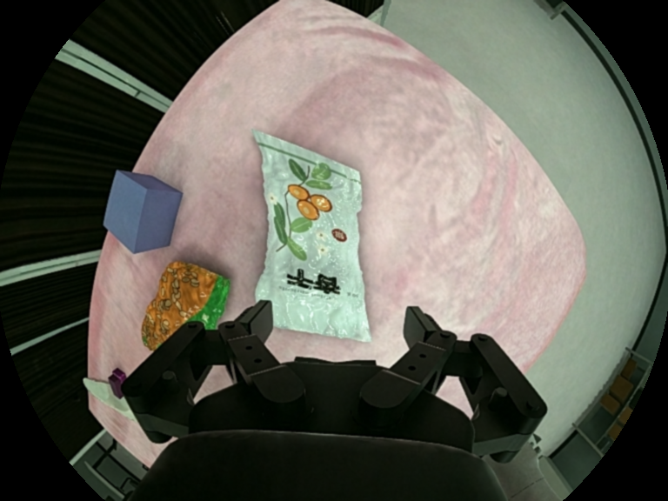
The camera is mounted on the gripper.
> camera to the purple cube at x=135, y=198 distance pls
[centimeters]
18.8
> camera to the white snack bag at x=326, y=244 distance pls
[centimeters]
22.2
> camera to pixel x=214, y=330 distance pls
[centimeters]
10.1
> camera to pixel x=143, y=137 distance pls
[centimeters]
52.3
> camera to pixel x=182, y=179 distance pls
[centimeters]
25.3
> camera to pixel x=274, y=163 distance pls
[centimeters]
22.0
> Pixel x=462, y=300 is how far from the camera, in centimeters?
26.2
